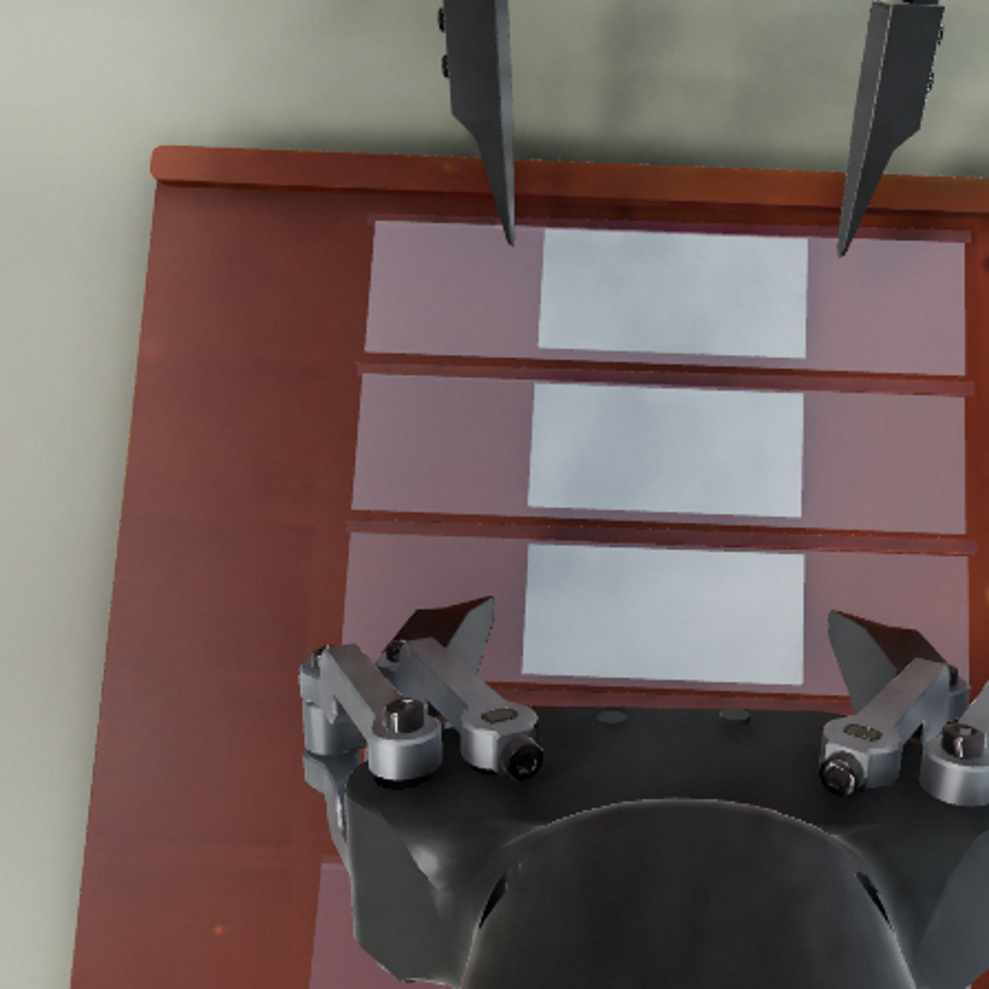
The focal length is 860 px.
Question: In the wrist cam view, is the translucent film at (477,460) up or down from where the gripper points, and by how much, in inches?
Answer: 1.5 inches up

Question: In the wrist cam view, is the surface at (802,418) up or down from where the gripper points, and by how much, in inches?
Answer: 1.9 inches up

Question: In the wrist cam view, is the white strip at (654,299) up or down from where the gripper points, and by how much, in inches?
Answer: 3.2 inches up

Question: In the wrist cam view, is the surface at (740,409) up or down from where the gripper points, and by how much, in inches?
Answer: 2.0 inches up

Question: In the wrist cam view, is the surface at (550,519) up or down from where the gripper points, and by how much, in inches?
Answer: 0.8 inches up

